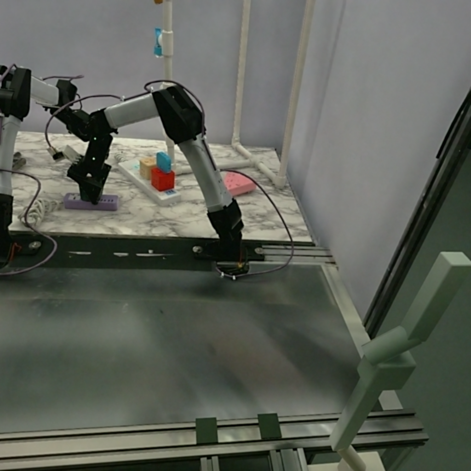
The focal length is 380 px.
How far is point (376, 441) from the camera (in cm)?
69.0
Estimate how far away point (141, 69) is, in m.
1.510
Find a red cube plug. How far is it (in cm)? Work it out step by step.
Position in the image: (157, 179)
Endpoints: (150, 179), (174, 179)
Span in pixels = 174 - 150 = 24 px
Physical span ~ 8.0 cm
Distance from the camera = focal length * physical span / span in pixels = 380 * 8.0 / 24 = 126.7 cm
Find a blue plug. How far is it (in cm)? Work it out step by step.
Position in the image: (165, 159)
Endpoints: (163, 152), (163, 172)
Span in pixels = 172 - 152 = 20 px
Physical span ~ 6.3 cm
Distance from the camera = focal length * physical span / span in pixels = 380 * 6.3 / 20 = 119.7 cm
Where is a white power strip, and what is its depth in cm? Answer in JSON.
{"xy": [166, 199], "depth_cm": 122.9}
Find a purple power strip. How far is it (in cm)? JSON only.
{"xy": [106, 203], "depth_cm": 116.8}
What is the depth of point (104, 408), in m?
0.680
